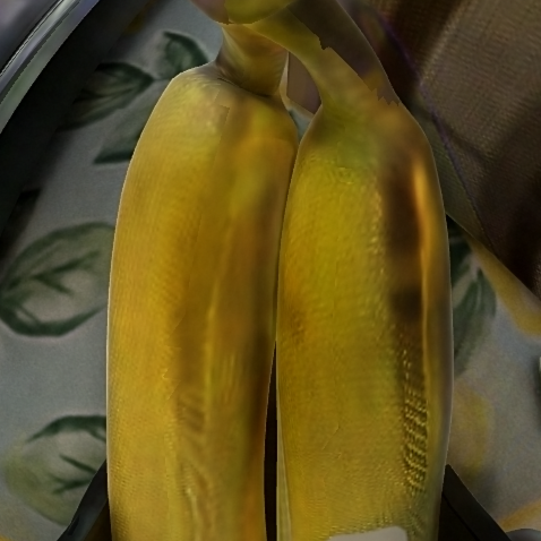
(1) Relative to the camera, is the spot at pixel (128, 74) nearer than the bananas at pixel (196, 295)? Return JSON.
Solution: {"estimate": false}
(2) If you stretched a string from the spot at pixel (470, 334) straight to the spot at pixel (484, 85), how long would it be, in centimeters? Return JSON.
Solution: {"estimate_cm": 6.7}
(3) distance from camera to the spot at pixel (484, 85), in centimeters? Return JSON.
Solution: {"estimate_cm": 6.8}
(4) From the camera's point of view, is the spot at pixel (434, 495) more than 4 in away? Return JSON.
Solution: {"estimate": false}
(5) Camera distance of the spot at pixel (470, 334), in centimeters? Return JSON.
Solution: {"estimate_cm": 10.3}
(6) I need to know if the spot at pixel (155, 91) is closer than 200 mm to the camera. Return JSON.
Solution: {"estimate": true}
